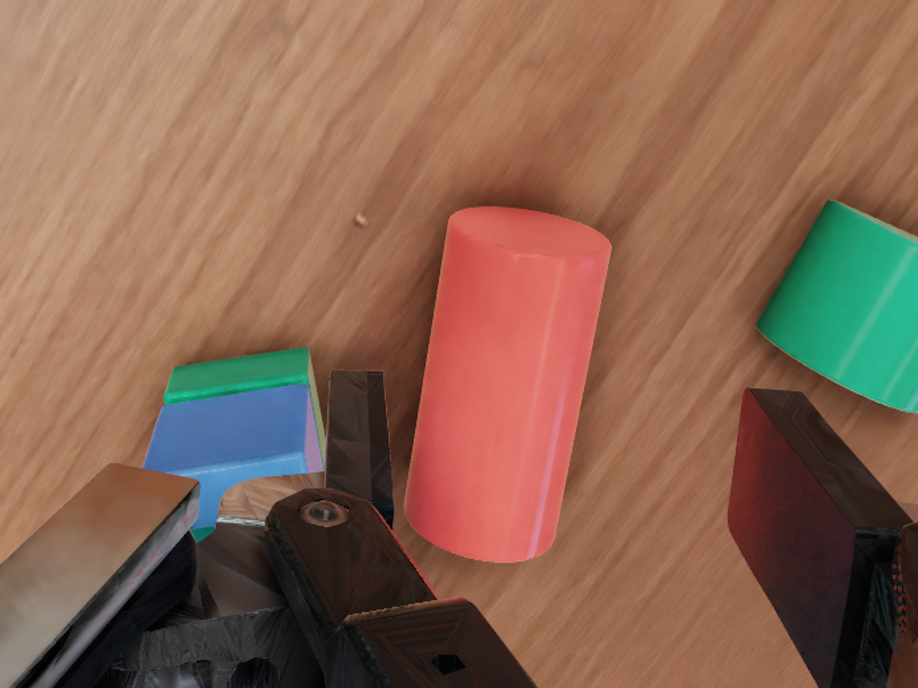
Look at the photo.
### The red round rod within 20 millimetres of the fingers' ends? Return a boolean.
false

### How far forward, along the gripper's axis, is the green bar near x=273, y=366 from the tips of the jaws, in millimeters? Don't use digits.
sixty-seven millimetres

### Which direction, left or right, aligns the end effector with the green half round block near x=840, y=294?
right

